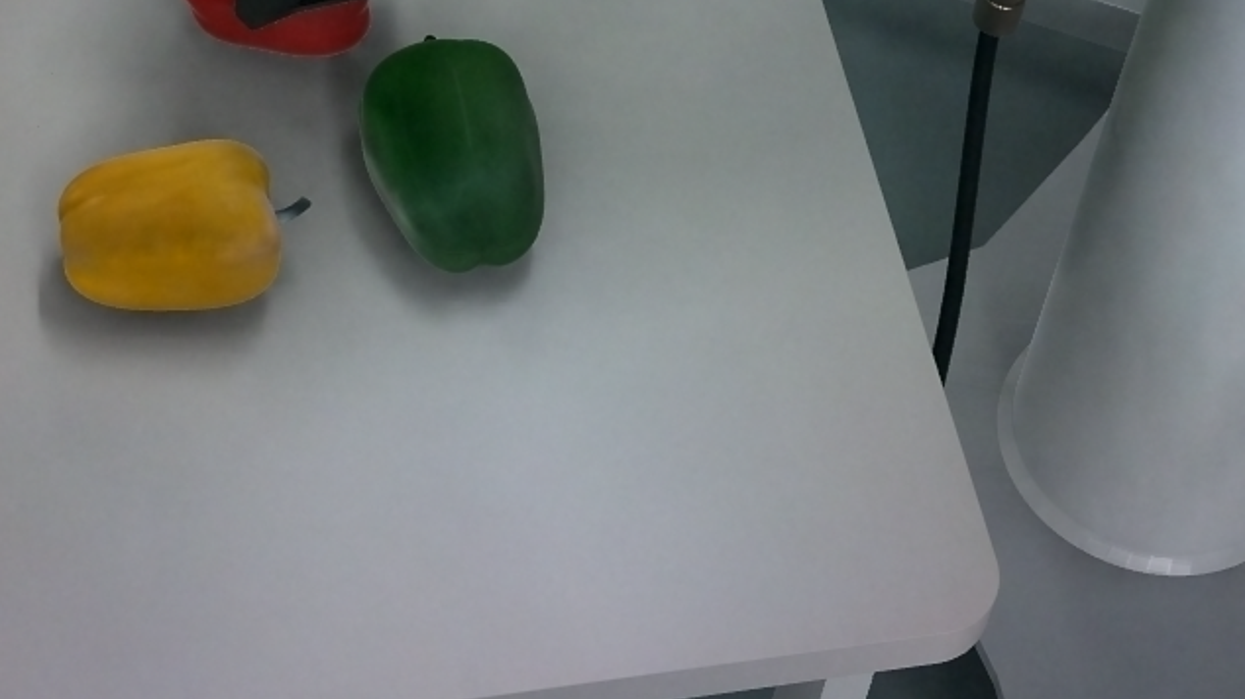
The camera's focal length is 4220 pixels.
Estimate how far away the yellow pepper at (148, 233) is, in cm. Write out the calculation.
True size ≈ 10.5 cm
Endpoints: (61, 248), (310, 207)
Size in pixels = √((310 - 61)² + (248 - 207)²) = 252 px
Distance = focal length · true size / size in pixels = 4220 · 10.5 / 252 = 175.8 cm
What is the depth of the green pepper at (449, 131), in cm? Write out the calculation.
True size ≈ 10.1 cm
Endpoints: (433, 35), (472, 270)
Size in pixels = √((472 - 433)² + (270 - 35)²) = 238 px
Distance = focal length · true size / size in pixels = 4220 · 10.1 / 238 = 179.1 cm
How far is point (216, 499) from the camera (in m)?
1.711
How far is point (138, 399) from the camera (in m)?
1.737
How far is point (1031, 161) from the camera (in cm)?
288.8
